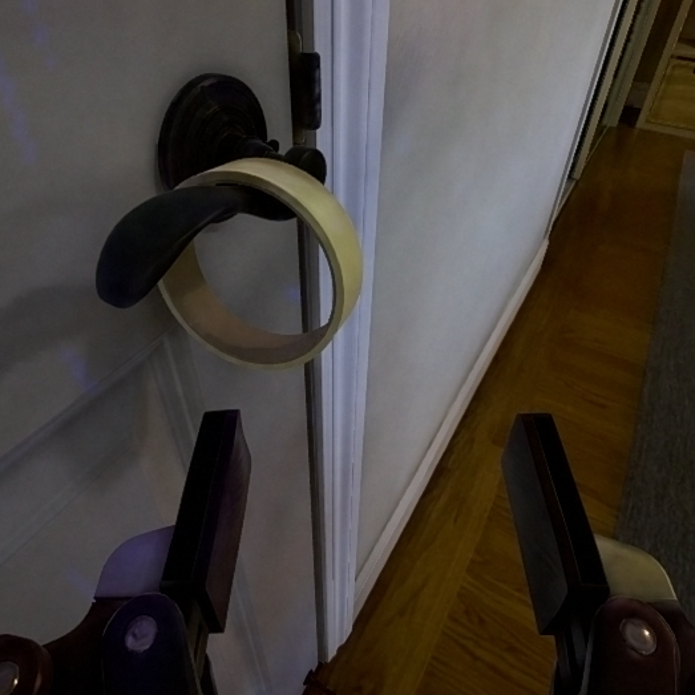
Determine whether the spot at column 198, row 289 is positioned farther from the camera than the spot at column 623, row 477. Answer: No.
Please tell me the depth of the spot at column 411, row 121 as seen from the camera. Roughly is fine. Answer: Approximately 41 centimetres.
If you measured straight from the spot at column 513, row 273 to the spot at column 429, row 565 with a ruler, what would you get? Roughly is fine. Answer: Approximately 73 centimetres.
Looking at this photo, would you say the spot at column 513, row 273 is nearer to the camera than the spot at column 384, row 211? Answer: No.
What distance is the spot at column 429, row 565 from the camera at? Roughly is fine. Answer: Approximately 102 centimetres.
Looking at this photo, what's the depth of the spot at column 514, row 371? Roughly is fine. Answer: Approximately 141 centimetres.
